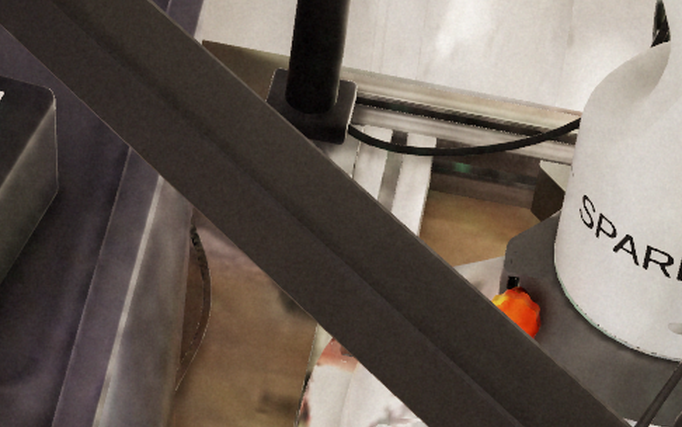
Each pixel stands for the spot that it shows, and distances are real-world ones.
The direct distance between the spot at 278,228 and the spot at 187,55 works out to 5.2 centimetres.
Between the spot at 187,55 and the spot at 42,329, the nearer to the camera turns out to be the spot at 187,55.
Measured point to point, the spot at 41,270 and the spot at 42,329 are 3.4 centimetres apart.
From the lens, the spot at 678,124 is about 96.8 centimetres away.
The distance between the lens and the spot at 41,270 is 111.3 centimetres.
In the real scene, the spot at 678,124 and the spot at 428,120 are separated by 42.0 centimetres, point to point.
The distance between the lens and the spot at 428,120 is 138.0 centimetres.
